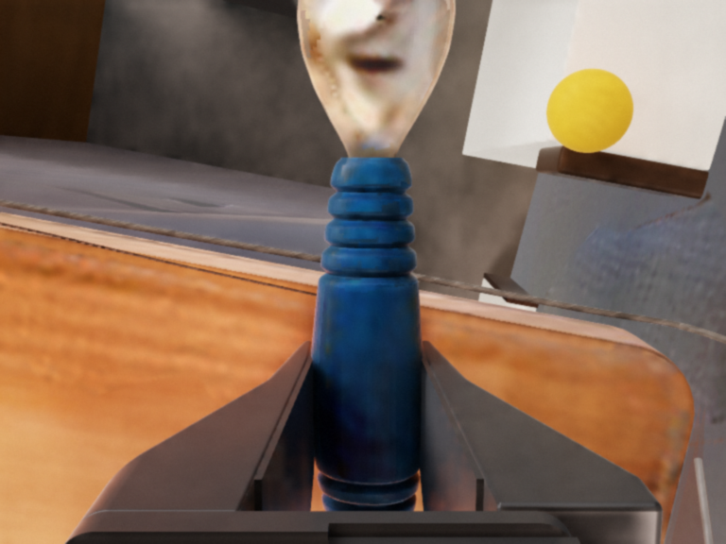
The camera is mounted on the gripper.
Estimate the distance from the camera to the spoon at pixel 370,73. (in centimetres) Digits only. 16.6
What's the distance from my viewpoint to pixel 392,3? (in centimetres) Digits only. 16.7
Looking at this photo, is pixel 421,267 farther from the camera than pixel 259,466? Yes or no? Yes.
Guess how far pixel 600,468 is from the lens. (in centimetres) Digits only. 10.9
